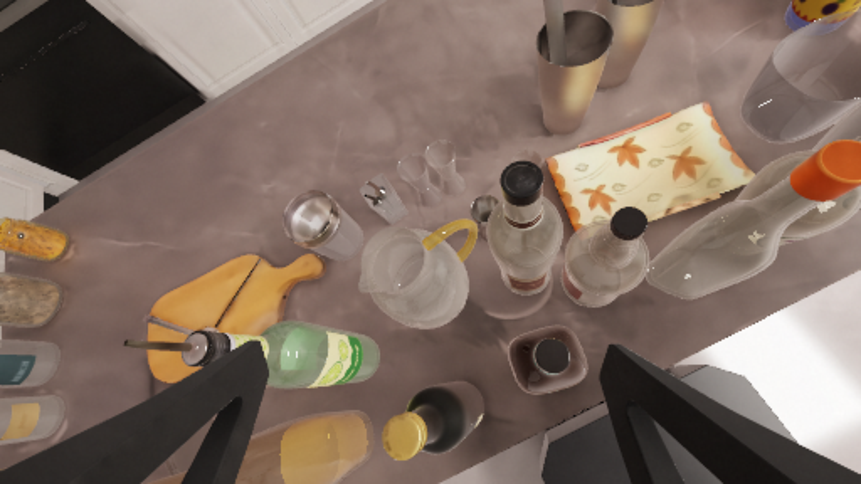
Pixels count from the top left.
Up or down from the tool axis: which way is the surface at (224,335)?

down

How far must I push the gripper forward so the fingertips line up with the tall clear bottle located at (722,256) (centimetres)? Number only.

22.4

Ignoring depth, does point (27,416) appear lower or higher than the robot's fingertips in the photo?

lower

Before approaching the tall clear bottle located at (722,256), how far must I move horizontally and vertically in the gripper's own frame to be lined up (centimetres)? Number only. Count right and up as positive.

(27.4, -9.6)

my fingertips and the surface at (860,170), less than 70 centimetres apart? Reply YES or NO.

YES

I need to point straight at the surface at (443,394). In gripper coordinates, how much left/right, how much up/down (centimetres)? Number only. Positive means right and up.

(1.0, -22.5)

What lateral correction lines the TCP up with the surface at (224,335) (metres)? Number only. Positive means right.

-0.179

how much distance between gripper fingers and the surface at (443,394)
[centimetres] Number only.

28.2

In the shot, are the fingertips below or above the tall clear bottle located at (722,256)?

below

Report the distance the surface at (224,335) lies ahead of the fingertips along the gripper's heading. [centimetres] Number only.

15.9

